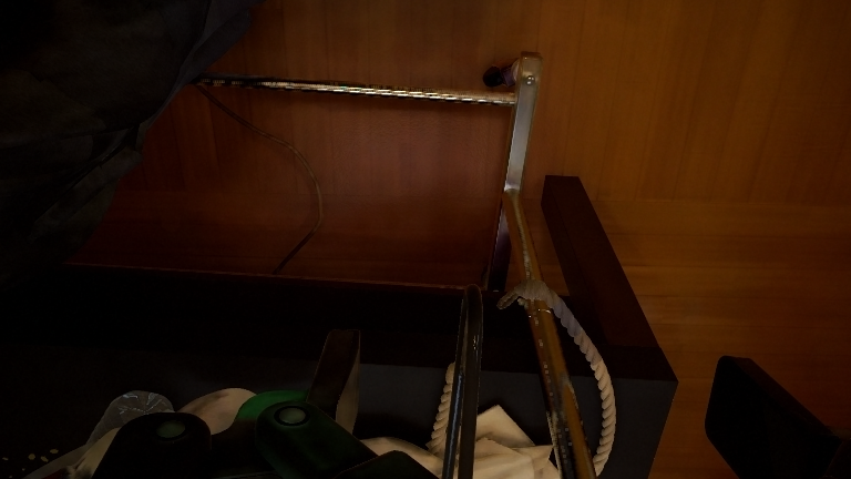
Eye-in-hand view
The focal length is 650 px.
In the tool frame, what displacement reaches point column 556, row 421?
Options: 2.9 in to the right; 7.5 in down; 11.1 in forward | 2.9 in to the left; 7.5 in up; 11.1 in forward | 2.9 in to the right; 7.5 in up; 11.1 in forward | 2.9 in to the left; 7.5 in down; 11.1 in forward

2.9 in to the right; 7.5 in down; 11.1 in forward

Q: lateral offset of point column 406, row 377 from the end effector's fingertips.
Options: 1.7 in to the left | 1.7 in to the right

1.7 in to the left

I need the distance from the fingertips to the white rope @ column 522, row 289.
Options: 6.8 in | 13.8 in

13.8 in

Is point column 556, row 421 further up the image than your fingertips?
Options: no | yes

no

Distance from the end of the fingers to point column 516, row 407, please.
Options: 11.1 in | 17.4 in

17.4 in

